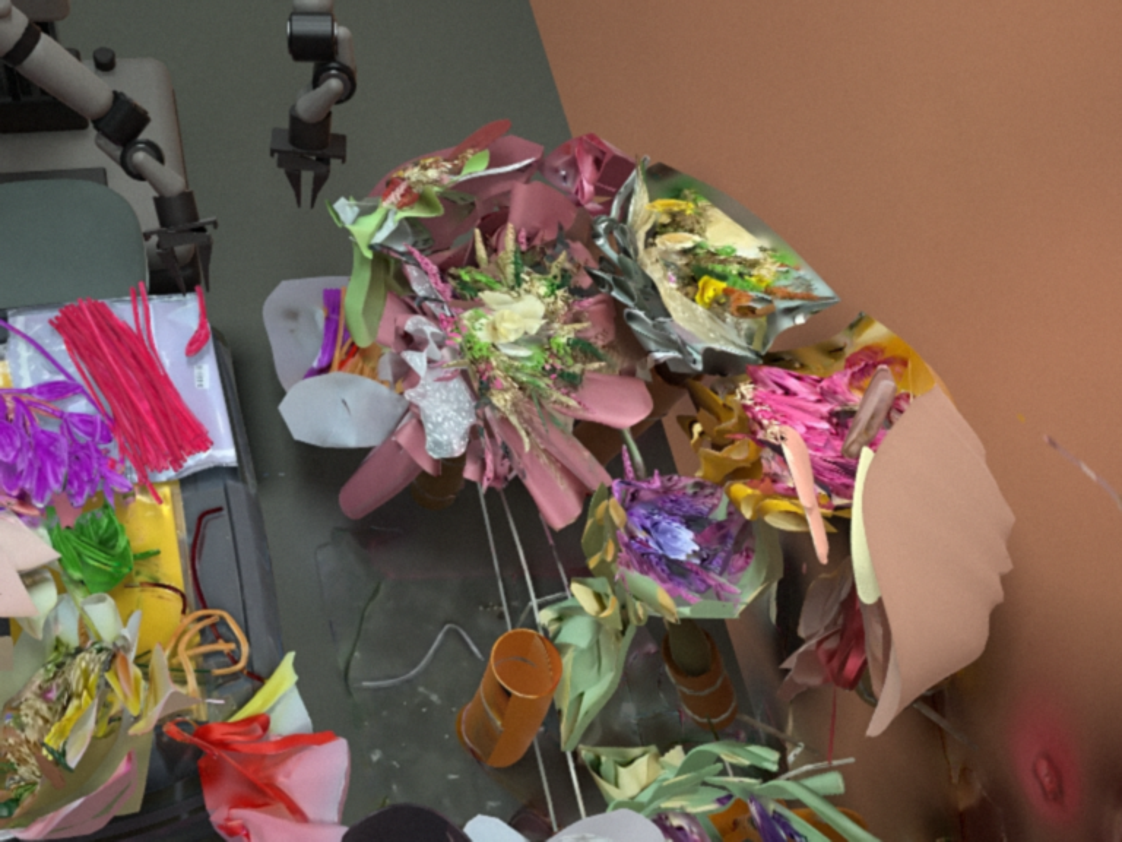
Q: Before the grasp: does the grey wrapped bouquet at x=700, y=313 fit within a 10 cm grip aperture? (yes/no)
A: no
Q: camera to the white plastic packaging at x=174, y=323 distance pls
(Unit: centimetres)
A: 187
